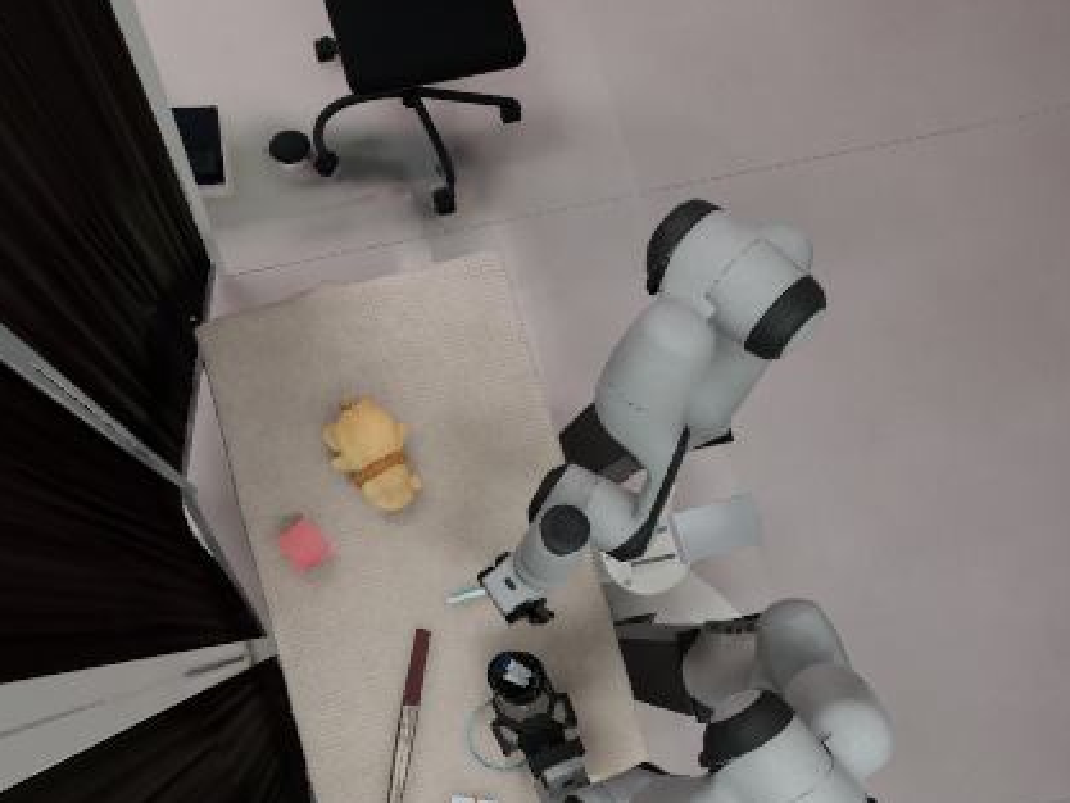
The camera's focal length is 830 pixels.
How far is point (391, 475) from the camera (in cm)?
145.7
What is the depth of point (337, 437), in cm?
147.7
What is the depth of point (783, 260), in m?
0.916
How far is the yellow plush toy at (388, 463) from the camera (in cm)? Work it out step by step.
Physical span ≈ 18.1 cm
Opposite edges: (341, 417), (414, 489)
Span in the image = √((414 - 341)² + (489 - 417)²) = 103 px
Distance from the camera = focal length × physical span / span in the image = 830 × 18.1 / 103 = 145.9 cm
